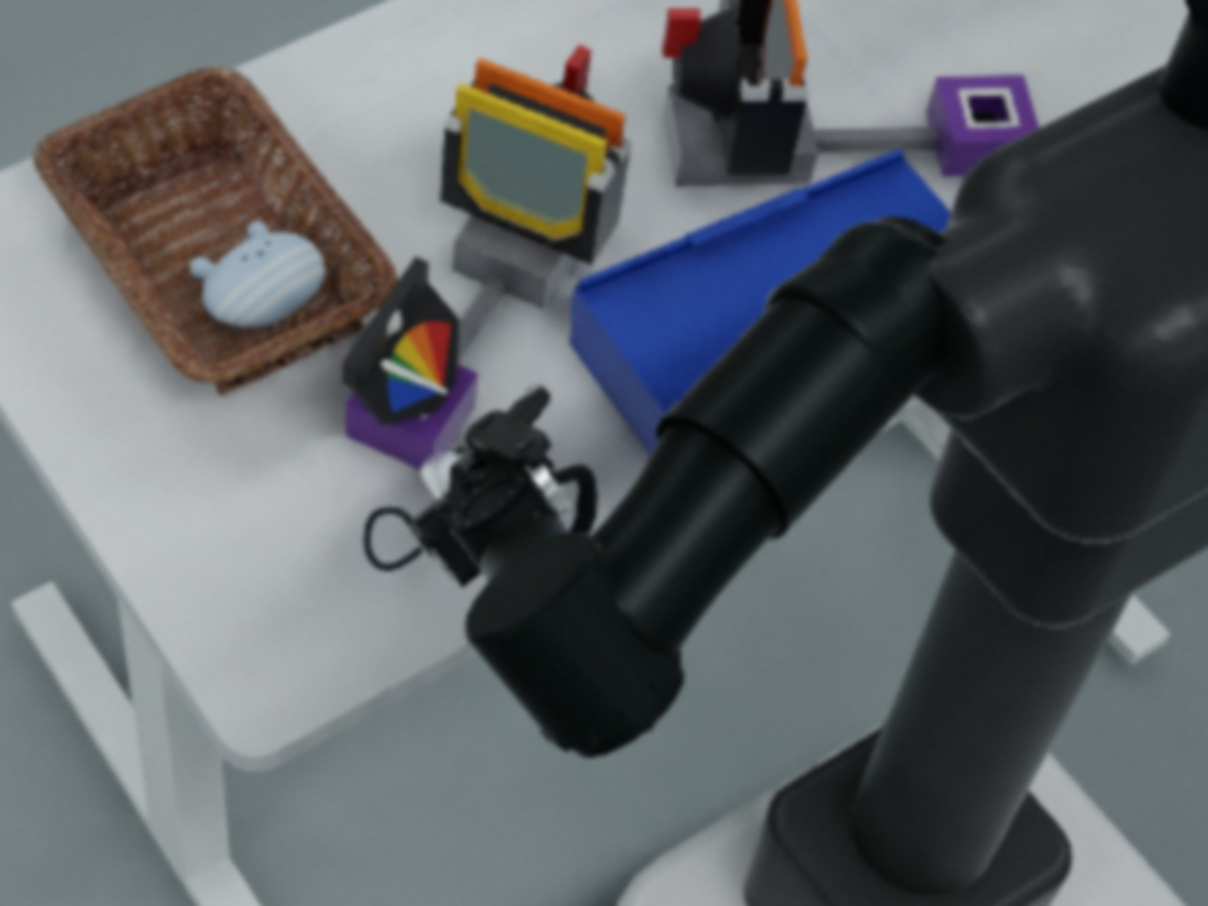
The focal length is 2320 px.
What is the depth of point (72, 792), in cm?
249.8
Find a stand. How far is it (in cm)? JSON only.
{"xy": [479, 248], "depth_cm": 188.2}
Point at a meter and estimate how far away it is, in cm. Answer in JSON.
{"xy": [407, 352], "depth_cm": 176.0}
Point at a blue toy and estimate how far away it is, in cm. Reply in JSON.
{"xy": [237, 292], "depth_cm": 182.1}
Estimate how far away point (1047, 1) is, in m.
2.108
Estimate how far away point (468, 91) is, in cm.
179.9
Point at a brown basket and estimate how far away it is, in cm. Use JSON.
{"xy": [171, 339], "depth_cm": 180.0}
